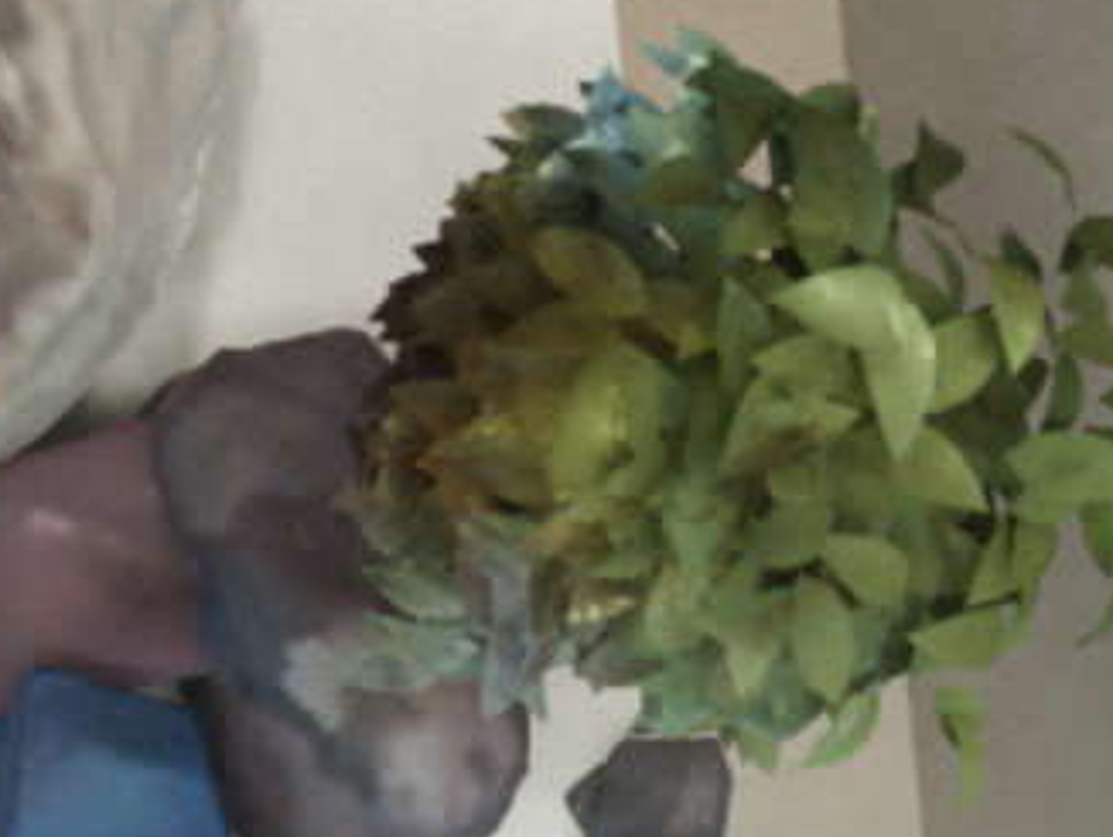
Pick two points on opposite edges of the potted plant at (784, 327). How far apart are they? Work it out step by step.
Real size ≈ 19.7 cm
Edges: (682, 737), (845, 82)
Apparent size = √((845 − 682)² + (737 − 82)²) = 675 px
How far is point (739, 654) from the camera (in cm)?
32.9
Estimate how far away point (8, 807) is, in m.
0.389
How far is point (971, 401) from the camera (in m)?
0.408
